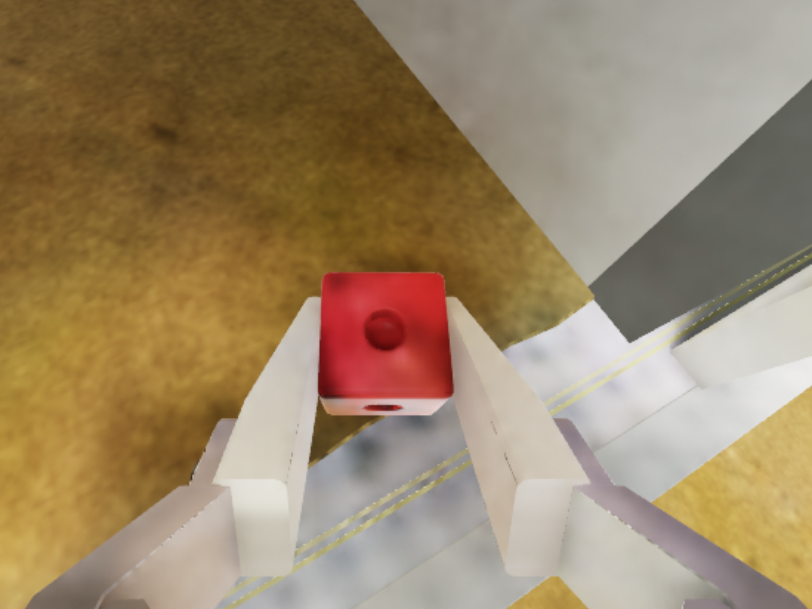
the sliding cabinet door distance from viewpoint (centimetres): 13.7
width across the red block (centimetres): 3.3
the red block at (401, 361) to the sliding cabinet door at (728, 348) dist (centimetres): 10.4
